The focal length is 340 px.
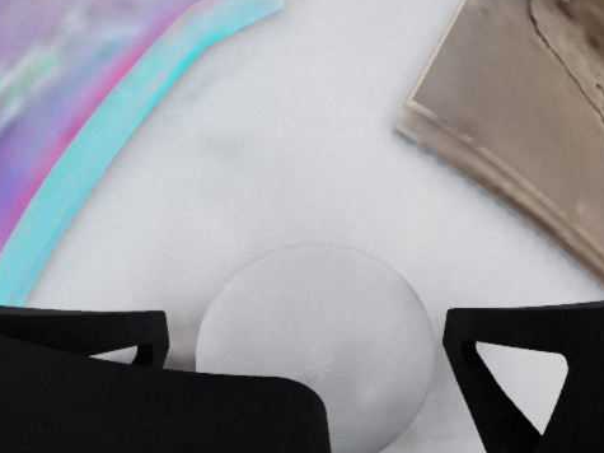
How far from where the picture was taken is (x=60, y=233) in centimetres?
13.4

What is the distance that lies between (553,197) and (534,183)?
12 mm

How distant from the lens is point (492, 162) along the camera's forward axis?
0.121 metres

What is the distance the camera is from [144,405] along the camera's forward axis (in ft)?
0.093

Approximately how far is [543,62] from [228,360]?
188 millimetres

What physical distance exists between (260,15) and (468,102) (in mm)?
113

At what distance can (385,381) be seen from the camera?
7.8 cm

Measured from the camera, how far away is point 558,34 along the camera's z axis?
13.0 centimetres

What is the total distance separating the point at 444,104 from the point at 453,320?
0.267 feet

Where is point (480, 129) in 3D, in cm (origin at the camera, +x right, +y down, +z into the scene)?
(7.2, -3.8, 12.1)

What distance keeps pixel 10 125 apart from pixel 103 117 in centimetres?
5.1

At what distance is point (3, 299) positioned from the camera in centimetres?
11.3

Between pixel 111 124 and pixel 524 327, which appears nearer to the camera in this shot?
pixel 524 327

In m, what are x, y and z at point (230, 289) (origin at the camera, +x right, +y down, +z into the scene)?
(-0.017, 0.015, 0.081)

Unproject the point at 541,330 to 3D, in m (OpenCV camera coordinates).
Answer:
(0.054, 0.024, 0.063)

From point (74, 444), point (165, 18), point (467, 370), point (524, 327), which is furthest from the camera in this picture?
point (165, 18)

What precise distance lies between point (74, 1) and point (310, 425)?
20.6 centimetres

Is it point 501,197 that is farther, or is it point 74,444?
point 501,197

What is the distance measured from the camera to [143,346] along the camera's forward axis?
0.097 metres

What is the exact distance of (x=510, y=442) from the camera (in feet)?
0.225

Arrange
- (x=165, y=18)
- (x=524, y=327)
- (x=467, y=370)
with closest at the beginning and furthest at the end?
(x=524, y=327), (x=467, y=370), (x=165, y=18)

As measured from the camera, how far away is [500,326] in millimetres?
79

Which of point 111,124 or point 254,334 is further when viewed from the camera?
point 111,124
